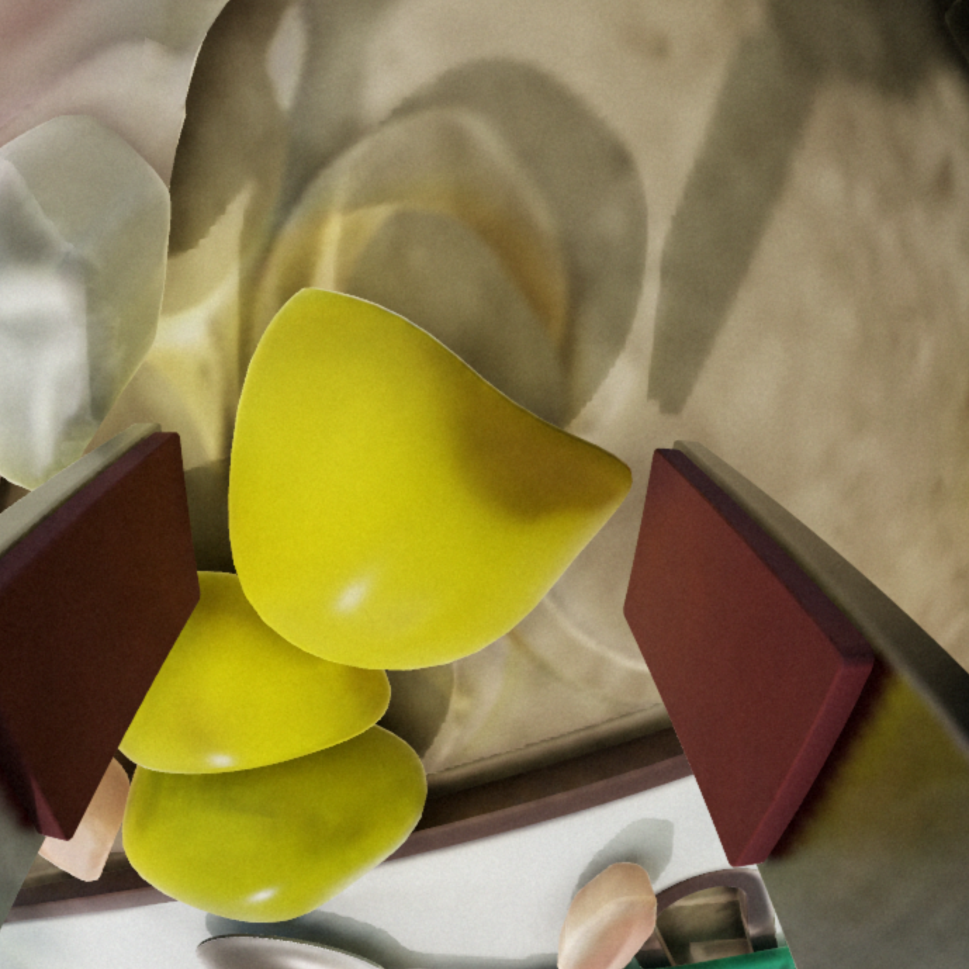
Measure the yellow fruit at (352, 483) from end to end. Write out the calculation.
True size ≈ 3.9 cm
Edges: (237, 408), (536, 604)
Size in the image = √((536 − 237)² + (604 − 408)²) = 358 px
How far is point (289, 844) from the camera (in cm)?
8.8
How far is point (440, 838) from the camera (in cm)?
11.6
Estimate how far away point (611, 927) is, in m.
0.110
